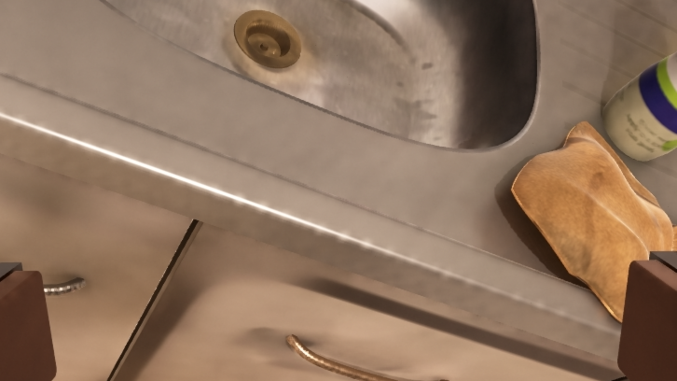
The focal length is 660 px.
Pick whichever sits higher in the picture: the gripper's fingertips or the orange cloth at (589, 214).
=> In the picture, the orange cloth at (589, 214) appears higher than the gripper's fingertips.
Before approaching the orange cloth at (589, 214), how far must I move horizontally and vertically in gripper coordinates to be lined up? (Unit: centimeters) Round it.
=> In the tool frame, pointing the fingers straight at the orange cloth at (589, 214) calls for a shift of 18 centimeters to the right and 8 centimeters down.
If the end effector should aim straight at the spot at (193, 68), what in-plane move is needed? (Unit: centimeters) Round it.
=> 8 centimeters to the left and 2 centimeters up, roughly.
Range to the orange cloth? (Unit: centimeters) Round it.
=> The camera is 44 centimeters from the orange cloth.
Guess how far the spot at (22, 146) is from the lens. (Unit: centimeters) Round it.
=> Maybe 34 centimeters.
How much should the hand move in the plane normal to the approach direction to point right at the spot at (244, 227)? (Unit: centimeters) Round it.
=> In the tool frame, pointing the fingers straight at the spot at (244, 227) calls for a shift of 5 centimeters to the left and 7 centimeters down.
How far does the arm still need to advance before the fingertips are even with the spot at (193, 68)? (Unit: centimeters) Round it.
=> 35 centimeters from the fingertips.
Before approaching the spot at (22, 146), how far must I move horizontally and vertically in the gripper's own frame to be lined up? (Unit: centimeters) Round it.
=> Aligning the claw with the spot at (22, 146) in the tool frame takes 16 centimeters to the left and 2 centimeters down.
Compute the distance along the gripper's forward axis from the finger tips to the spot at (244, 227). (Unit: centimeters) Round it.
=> That'd be 29 centimeters.
